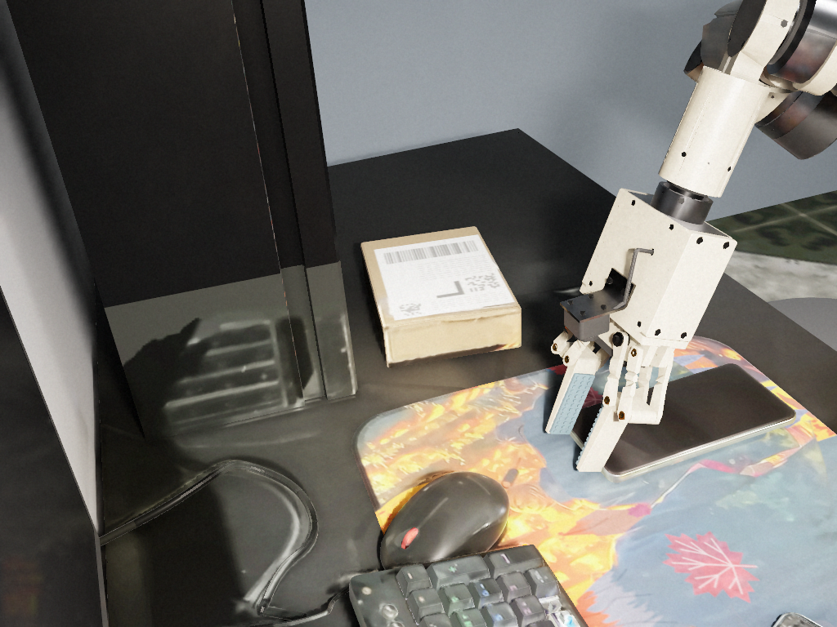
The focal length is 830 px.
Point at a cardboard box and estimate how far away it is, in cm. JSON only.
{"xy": [462, 295], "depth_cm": 77.3}
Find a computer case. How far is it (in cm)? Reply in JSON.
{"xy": [254, 281], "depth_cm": 64.3}
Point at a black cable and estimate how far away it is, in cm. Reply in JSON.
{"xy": [275, 580], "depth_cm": 55.3}
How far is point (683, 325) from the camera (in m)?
0.55
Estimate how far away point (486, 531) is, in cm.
55.6
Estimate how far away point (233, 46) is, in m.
0.55
